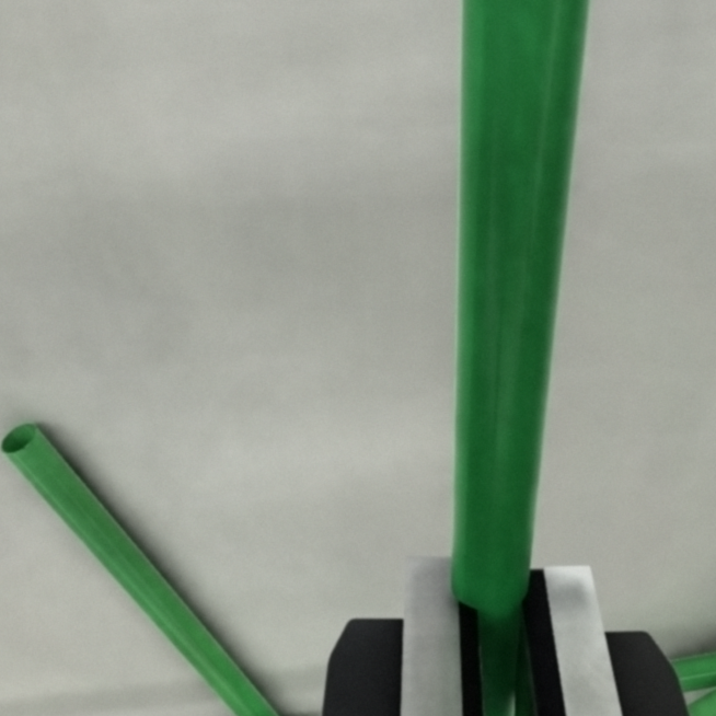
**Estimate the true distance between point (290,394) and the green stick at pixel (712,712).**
about 11.9 centimetres

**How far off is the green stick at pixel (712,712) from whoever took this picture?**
about 23.9 centimetres

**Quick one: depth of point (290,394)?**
about 20.1 centimetres

